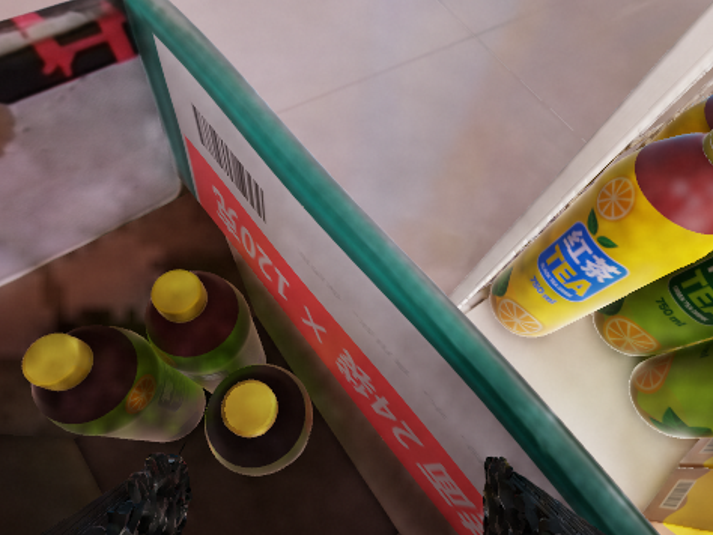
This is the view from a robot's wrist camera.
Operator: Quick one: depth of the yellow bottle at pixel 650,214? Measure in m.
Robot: 0.231 meters
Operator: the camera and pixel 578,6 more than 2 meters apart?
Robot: No
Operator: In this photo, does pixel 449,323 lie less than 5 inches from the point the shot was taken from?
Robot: Yes
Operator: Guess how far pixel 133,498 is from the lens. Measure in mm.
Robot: 68 millimeters
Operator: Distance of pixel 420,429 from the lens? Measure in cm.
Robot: 14.9 centimeters
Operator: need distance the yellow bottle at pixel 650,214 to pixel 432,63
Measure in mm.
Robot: 607 millimeters
